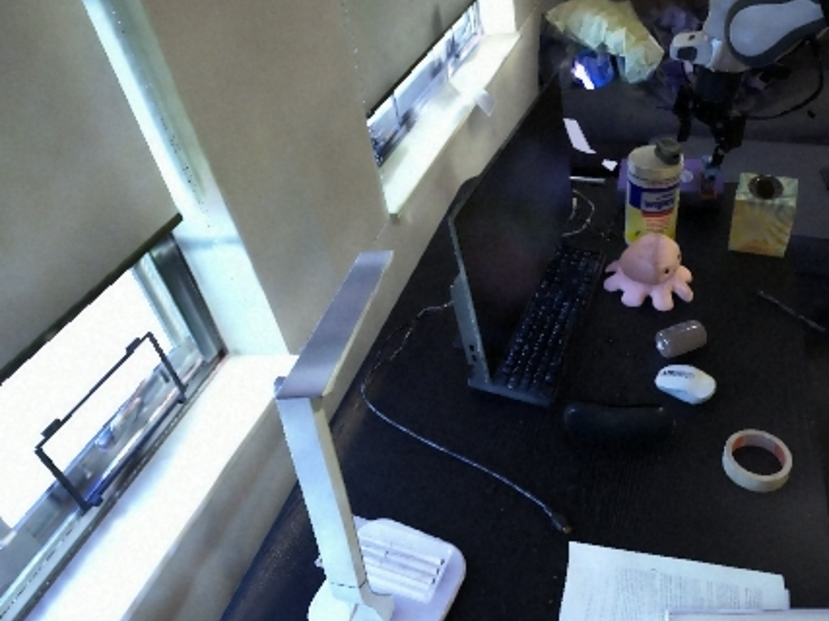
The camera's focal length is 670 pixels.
The beige tape roll at [775, 445] is approximately 0.099 m in width.
The physical width of the patterned tissue box at [752, 214] comes out to 0.115 m.
Based on the photo, the length of the black case at [608, 425] is estimated at 0.161 m.
Along its longest axis, the patterned tissue box at [752, 214] measures 0.169 m.
The distance from the camera to the black case at [608, 425] is 1.016 m.
The wipes canister at [659, 214] is at a depth of 1.394 m.
